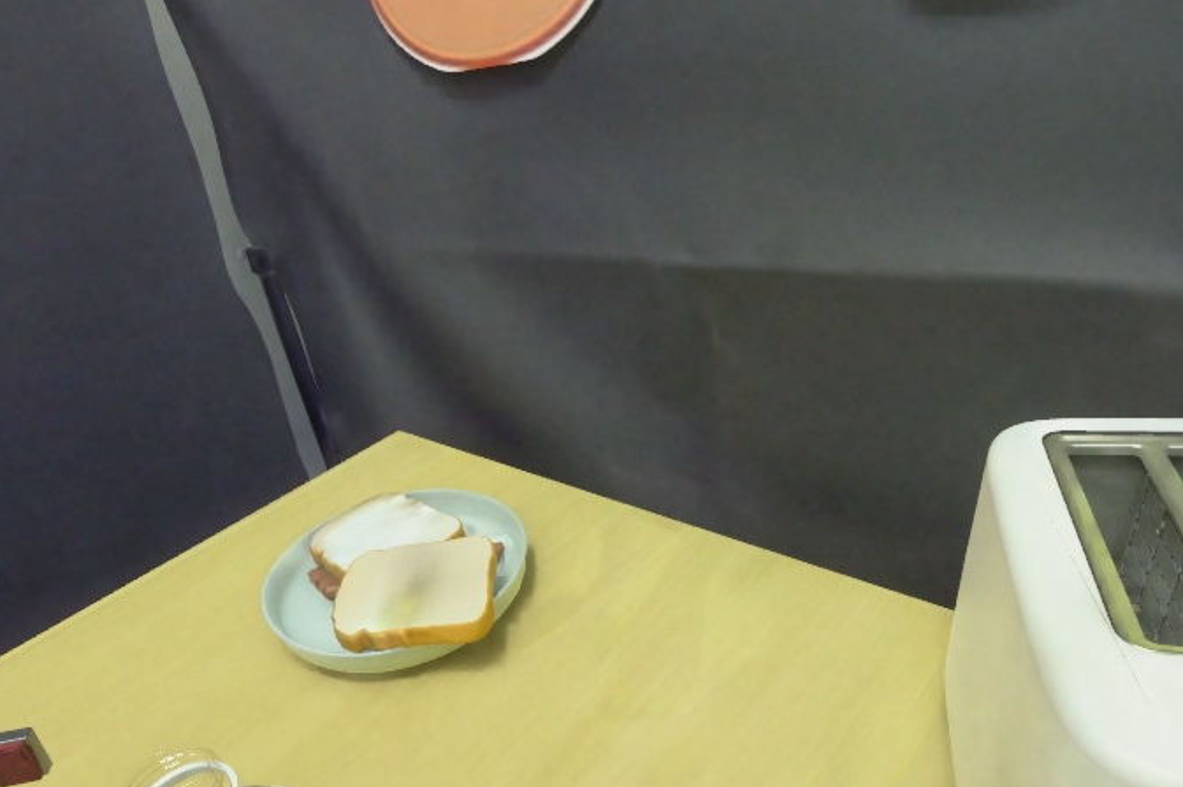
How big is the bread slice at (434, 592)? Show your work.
Actual size: about 11.2 cm
Edge pixels: (334, 601), (493, 587)
Size in pixels = sqrt((493 - 334)^2 + (601 - 587)^2) = 160 px
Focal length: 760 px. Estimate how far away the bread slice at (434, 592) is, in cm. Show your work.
Distance from the camera = focal length * actual size / size in pixels = 760 * 11.2 / 160 = 53.2 cm
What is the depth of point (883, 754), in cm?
41.3
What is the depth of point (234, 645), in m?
0.589
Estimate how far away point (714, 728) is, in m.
0.447
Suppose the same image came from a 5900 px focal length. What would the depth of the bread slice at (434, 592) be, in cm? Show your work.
Distance from the camera = focal length * actual size / size in pixels = 5900 * 11.2 / 160 = 413.0 cm
